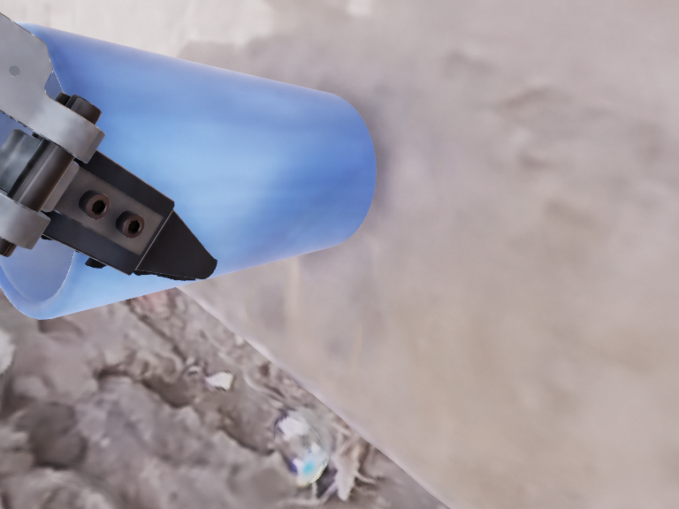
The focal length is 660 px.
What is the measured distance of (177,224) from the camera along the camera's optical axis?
15.8 centimetres

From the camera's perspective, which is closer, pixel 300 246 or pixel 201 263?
pixel 201 263

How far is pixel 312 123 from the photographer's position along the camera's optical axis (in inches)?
8.03

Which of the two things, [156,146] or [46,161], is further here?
[156,146]

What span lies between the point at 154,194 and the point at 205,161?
3.0 centimetres

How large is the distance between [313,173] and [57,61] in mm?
80

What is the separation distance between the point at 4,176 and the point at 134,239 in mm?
36

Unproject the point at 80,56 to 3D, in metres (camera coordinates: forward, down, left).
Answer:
(0.152, -0.046, 0.060)

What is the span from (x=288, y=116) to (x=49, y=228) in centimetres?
9.0

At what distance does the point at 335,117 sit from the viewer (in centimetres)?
21.5

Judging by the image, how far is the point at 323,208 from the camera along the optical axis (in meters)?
0.208

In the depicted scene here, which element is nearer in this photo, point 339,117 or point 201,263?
point 201,263

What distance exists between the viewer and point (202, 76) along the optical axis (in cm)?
18.1

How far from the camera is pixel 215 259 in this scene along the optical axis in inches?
7.01

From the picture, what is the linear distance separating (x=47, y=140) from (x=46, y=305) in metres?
0.072

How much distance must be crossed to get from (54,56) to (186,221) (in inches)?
1.90

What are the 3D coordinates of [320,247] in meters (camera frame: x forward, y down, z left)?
(0.230, -0.002, 0.007)

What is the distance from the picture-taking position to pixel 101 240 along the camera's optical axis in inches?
5.30

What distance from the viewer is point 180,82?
0.171 metres

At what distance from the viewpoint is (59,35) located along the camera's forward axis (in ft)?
0.509

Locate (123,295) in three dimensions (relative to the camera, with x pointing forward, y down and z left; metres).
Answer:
(0.173, 0.011, 0.057)

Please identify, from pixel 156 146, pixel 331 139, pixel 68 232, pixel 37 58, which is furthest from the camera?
pixel 331 139

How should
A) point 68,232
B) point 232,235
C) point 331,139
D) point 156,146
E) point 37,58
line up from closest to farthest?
point 37,58
point 68,232
point 156,146
point 232,235
point 331,139
